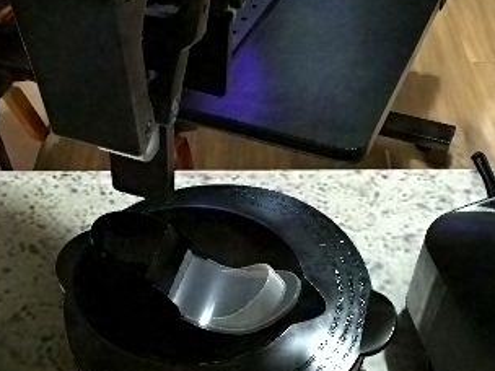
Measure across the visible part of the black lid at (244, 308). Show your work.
Real size ≈ 14.7 cm
Edge pixels: (77, 369), (364, 265)
Size in the image = √((364 − 77)² + (369 − 265)²) = 305 px
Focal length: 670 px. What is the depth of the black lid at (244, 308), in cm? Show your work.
Distance = focal length × real size ÷ size in the image = 670 × 14.7 ÷ 305 = 32.3 cm
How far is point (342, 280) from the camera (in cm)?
32.5
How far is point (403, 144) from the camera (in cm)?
166.2
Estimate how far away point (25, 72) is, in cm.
66.4
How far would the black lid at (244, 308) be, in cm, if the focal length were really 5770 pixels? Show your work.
Distance = focal length × real size ÷ size in the image = 5770 × 14.7 ÷ 305 = 278.1 cm
